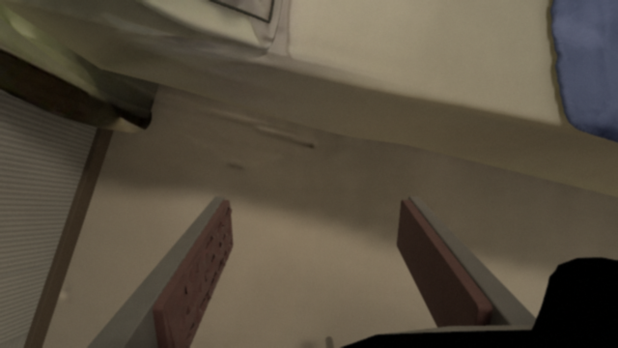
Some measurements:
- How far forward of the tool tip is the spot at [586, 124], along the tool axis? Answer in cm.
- 28 cm
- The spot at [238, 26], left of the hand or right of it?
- left
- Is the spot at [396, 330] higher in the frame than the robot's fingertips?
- no
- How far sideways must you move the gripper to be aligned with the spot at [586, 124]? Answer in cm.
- 34 cm to the right
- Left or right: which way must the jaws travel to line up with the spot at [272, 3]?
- left
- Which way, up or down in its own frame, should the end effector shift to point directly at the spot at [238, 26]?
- up
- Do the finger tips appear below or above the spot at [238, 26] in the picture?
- below
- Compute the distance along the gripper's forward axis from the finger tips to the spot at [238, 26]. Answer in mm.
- 324 mm
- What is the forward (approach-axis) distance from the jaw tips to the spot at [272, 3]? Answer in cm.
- 35 cm
